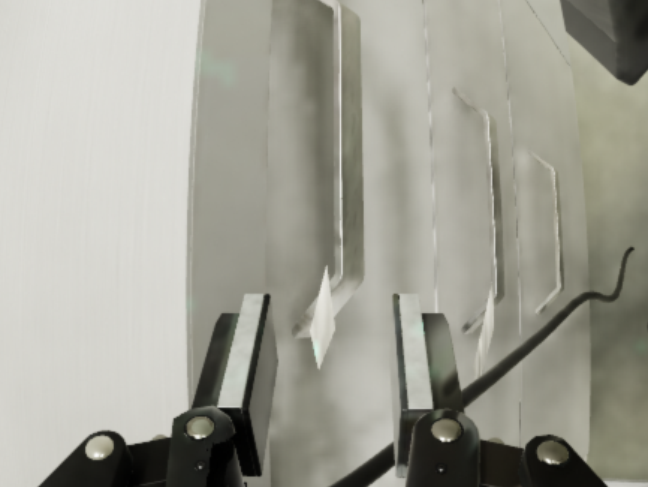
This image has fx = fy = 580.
The drawer at (469, 51) is at a depth of 475 mm.
Measured from the camera, the surface at (241, 105) is 208 mm away.
From the lens, the surface at (5, 170) is about 286 mm away.
Looking at the surface at (208, 230) and the surface at (341, 439), what sits nearer the lens is the surface at (208, 230).
The surface at (262, 195) appears at a camera distance of 214 mm.
In this image, the depth of the surface at (144, 104) is roughly 206 mm.
